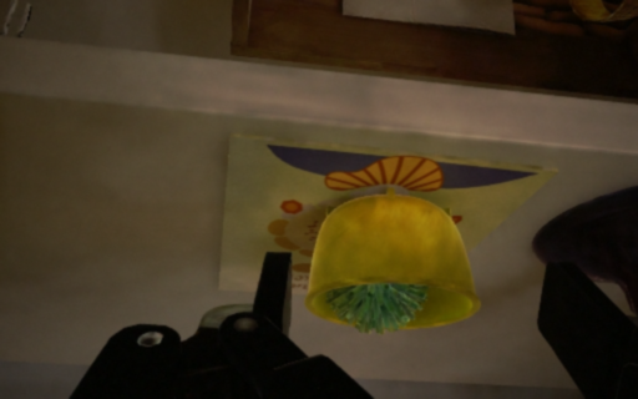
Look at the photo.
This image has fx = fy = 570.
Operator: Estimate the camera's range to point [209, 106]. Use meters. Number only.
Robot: 0.16
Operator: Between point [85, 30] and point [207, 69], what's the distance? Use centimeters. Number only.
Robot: 43
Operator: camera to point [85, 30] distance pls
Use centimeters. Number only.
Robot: 54
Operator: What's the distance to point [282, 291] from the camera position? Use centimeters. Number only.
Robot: 14
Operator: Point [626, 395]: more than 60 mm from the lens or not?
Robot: Yep.
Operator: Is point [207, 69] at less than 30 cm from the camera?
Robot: Yep.
